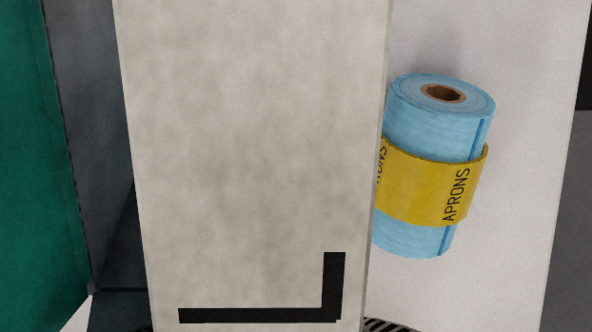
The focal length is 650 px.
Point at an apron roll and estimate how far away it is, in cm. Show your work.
Location: (412, 113)
Edge pixels: (385, 104), (488, 130)
Apparent size = √((488 - 385)² + (130 - 104)²) = 106 px
Actual size ≈ 6.6 cm
Distance from the camera = focal length · actual size / apparent size = 650 · 6.6 / 106 = 40.5 cm
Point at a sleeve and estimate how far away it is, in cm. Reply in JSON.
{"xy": [403, 198], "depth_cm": 42.0}
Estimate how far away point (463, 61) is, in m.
0.45
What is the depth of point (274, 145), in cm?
11.3
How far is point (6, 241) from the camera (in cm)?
18.3
